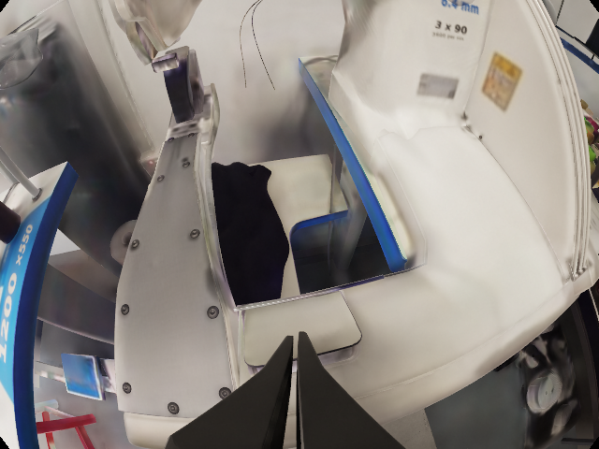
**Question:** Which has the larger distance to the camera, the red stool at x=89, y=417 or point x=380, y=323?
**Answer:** the red stool at x=89, y=417

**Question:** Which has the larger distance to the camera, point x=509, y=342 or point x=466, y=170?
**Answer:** point x=466, y=170

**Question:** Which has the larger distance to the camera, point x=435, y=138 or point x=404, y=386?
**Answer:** point x=435, y=138

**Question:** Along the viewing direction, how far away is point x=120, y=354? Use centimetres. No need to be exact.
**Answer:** 13cm

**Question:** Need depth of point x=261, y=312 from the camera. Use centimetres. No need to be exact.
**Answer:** 16cm

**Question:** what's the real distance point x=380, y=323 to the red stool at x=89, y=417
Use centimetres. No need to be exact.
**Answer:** 139cm

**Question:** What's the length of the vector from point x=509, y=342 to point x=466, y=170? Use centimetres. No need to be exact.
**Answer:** 18cm

